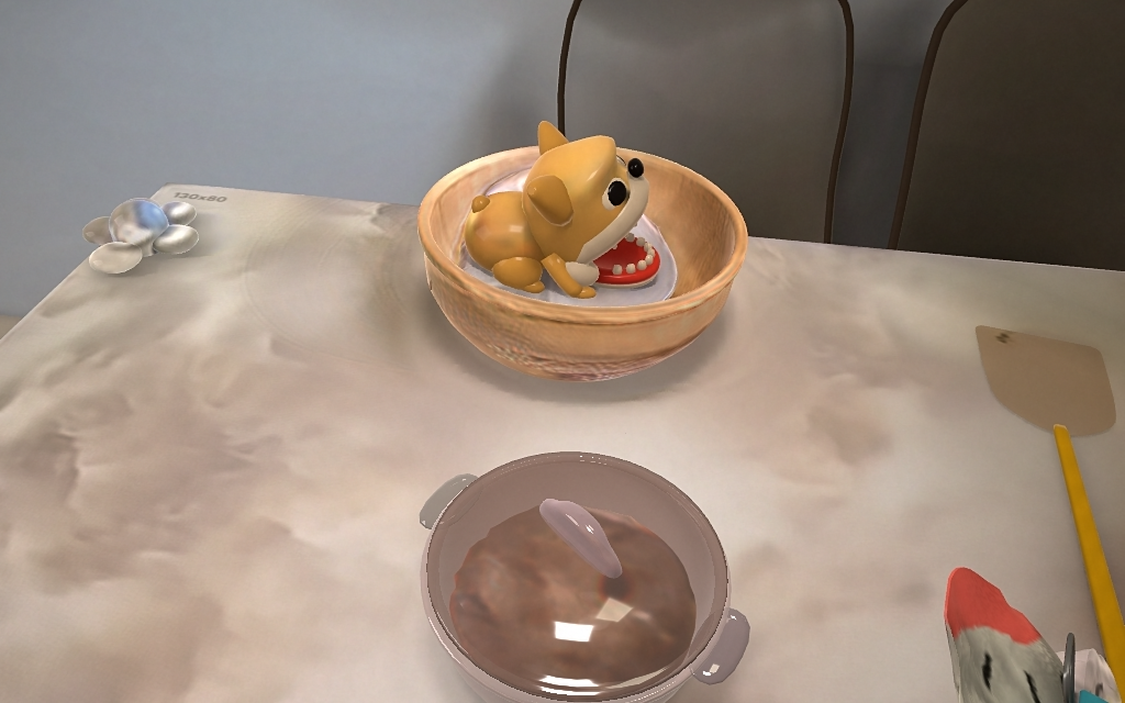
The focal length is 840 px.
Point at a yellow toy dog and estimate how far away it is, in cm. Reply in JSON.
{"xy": [516, 229], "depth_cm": 63.8}
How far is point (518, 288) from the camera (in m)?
0.654
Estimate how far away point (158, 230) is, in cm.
74.5
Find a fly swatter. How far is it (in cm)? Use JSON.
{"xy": [1035, 369], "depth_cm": 67.7}
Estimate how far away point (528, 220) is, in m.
0.639
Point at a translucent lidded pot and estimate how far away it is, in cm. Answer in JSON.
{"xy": [546, 583], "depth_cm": 40.1}
